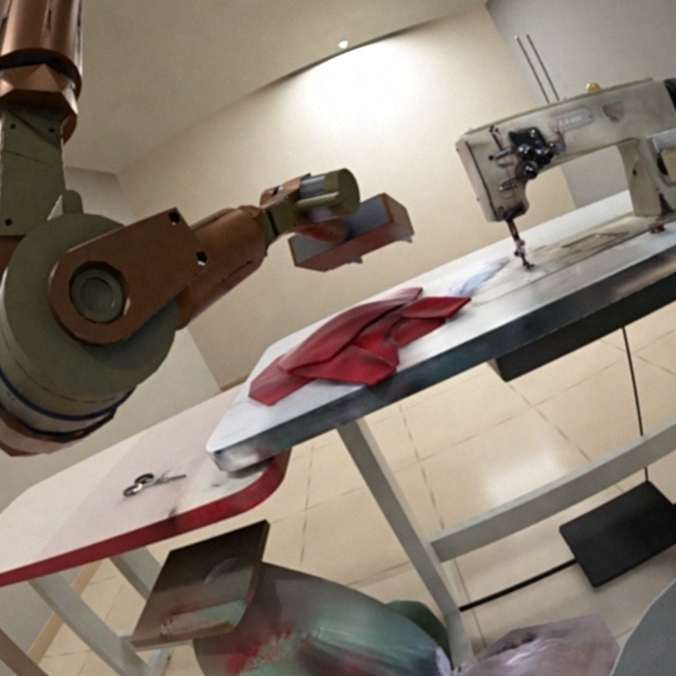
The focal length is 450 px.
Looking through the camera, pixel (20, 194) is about 15.4 centimeters away.
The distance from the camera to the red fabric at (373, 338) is 56.4 centimeters.
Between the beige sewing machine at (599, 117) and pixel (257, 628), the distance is 92.1 centimeters.
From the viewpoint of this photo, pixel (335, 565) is 135.1 centimeters away.
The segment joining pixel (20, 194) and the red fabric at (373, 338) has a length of 45.3 centimeters.
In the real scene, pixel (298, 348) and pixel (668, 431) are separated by 89.0 centimeters, point to point.
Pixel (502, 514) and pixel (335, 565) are 67.6 centimeters apart.
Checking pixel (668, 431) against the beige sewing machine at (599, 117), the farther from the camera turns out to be pixel (668, 431).
